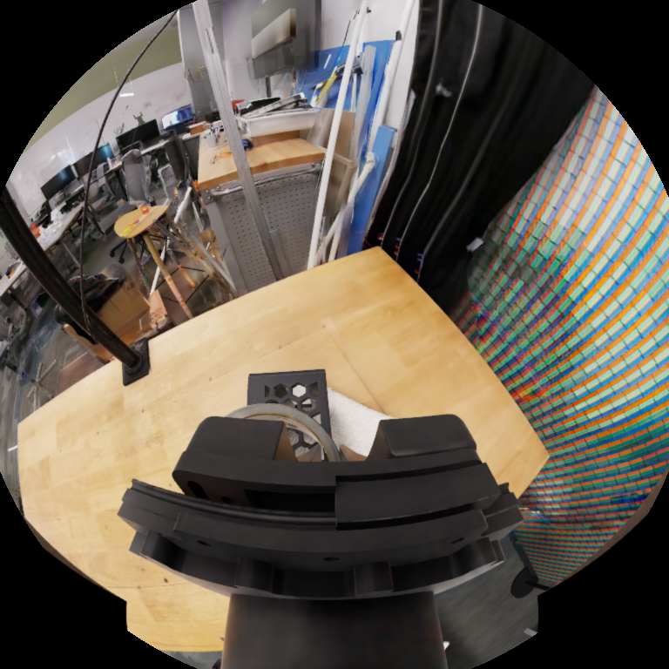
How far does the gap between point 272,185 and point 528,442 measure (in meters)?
1.100

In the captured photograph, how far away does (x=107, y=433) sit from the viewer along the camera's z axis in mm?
307

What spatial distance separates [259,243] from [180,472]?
1.128 meters

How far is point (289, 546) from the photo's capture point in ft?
0.081

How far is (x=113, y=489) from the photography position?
25.2 cm

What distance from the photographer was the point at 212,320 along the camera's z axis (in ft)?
1.474

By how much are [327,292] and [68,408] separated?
2.205ft

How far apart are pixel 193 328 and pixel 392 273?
430 mm

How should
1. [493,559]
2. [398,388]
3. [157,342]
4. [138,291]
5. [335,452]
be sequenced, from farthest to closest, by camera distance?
[138,291], [157,342], [398,388], [335,452], [493,559]

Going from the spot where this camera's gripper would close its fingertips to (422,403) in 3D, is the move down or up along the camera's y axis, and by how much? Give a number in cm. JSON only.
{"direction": "down", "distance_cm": 3.5}

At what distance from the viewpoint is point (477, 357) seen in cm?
41.3

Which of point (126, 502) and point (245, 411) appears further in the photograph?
point (245, 411)

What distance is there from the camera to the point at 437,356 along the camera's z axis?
0.414 meters

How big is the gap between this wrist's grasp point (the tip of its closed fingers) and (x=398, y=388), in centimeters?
25.4

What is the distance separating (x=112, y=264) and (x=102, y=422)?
27.23 inches

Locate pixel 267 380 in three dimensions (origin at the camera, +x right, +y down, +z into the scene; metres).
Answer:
(-0.066, 0.045, 0.236)

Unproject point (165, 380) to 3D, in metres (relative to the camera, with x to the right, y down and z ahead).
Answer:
(-0.307, 0.083, 0.377)

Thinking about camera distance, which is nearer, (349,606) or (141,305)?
(349,606)

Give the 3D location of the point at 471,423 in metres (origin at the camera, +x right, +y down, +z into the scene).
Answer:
(0.224, 0.146, 0.346)

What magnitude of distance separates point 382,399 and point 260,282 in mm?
1026

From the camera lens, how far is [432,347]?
424 mm

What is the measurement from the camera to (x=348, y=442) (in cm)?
32.7

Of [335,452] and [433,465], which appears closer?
[433,465]

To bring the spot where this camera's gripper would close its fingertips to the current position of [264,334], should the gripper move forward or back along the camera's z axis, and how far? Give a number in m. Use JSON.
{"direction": "forward", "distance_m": 0.283}

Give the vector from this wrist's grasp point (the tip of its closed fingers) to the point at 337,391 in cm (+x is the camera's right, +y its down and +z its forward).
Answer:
(0.8, 1.4, 22.8)

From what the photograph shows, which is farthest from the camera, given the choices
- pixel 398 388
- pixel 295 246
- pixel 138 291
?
pixel 295 246

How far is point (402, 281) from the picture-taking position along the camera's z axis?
51.0 cm
